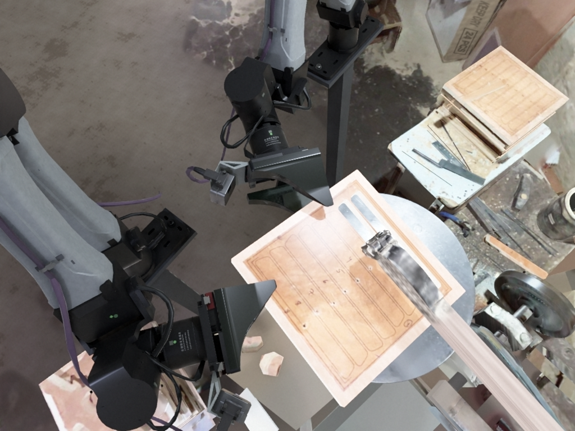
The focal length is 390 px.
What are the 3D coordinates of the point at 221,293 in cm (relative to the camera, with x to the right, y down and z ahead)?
(-8.2, 9.7, 48.5)

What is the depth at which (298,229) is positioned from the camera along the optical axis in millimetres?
554

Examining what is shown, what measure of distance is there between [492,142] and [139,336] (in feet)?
3.32

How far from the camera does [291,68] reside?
0.58 m

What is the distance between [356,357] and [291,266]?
14.3 centimetres

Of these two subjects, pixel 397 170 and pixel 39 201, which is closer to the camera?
pixel 39 201

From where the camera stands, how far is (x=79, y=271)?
1.323ft

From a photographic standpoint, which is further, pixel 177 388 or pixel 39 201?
pixel 177 388

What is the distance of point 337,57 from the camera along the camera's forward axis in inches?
32.86

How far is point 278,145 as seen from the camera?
0.58 metres

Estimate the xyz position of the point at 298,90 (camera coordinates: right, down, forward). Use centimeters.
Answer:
(1.7, -19.5, 61.0)

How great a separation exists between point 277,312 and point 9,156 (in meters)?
0.34

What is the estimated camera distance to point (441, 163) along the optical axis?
44.71 inches

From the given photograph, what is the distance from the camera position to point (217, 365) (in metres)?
0.45

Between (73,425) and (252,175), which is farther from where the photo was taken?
(73,425)

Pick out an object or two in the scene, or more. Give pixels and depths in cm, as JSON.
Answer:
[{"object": "grey metal clamp", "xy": [374, 255], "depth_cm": 49.1}, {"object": "wooden board", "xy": [506, 105], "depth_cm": 104.2}, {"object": "stool", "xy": [443, 196], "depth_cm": 110.5}]

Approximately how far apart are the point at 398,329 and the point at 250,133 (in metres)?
0.34

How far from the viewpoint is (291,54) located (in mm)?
572
